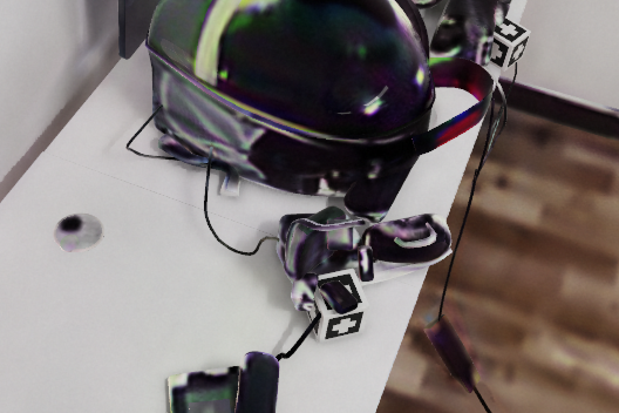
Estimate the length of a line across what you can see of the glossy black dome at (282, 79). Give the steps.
Actual span ≈ 44.5 cm
Endpoints: (152, 15), (429, 151)
Apparent span = √((429 - 152)² + (151 - 15)²) = 309 px
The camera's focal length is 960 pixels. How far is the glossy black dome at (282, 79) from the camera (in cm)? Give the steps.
Distance = focal length × actual span / apparent span = 960 × 44.5 / 309 = 138.3 cm
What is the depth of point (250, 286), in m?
1.354
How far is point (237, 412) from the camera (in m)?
1.154
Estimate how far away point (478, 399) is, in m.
2.146
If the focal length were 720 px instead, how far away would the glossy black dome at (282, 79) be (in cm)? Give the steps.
Distance = focal length × actual span / apparent span = 720 × 44.5 / 309 = 103.7 cm
